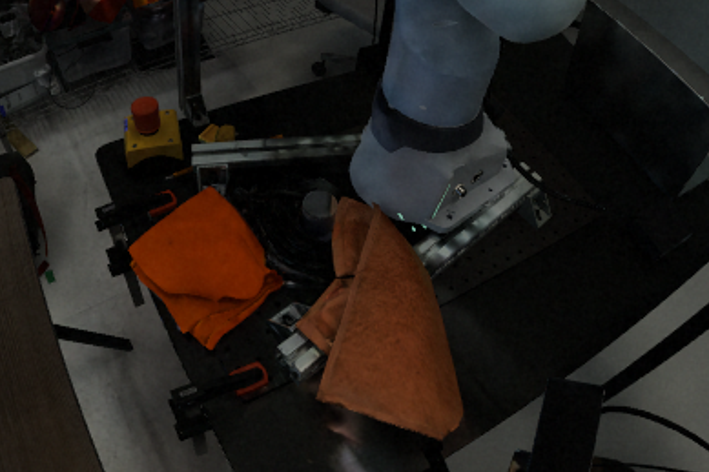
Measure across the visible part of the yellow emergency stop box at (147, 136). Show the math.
Real span ~ 7.7 cm
Opposite edges: (124, 139), (180, 132)
Span in the image = sqrt((180 - 124)**2 + (139 - 132)**2) = 56 px
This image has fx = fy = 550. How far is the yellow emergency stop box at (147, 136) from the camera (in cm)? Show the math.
Depth = focal length * real span / span in the image = 550 * 7.7 / 56 = 75.6 cm
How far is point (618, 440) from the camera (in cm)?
125.7
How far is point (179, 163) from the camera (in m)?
0.74
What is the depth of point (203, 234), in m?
0.66
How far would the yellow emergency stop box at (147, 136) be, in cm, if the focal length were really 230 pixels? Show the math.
Depth = focal length * real span / span in the image = 230 * 7.7 / 56 = 31.6 cm
